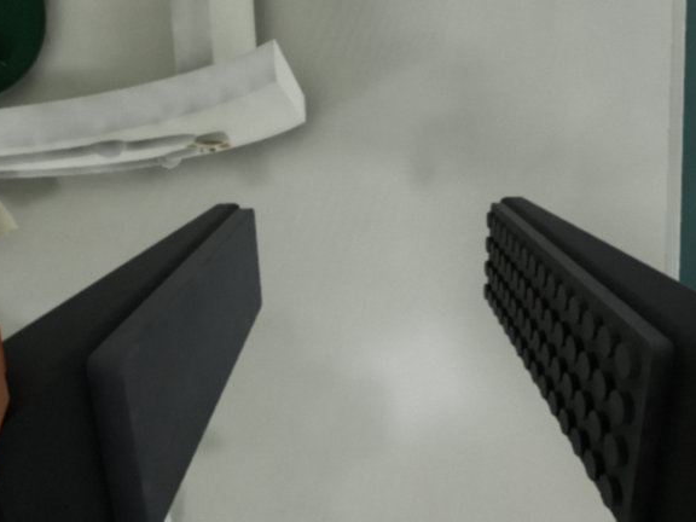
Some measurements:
What distance separates the point at (198, 230) from the camera in centimeters? No need to be exact. Number only.
9

Depth estimate for the point at (70, 85), please. Report lengths in centimeters. No need to be exact. Number only.
17

Which sits in front relative to the camera, the point at (6, 94) or the point at (533, 280)?
point at (533, 280)

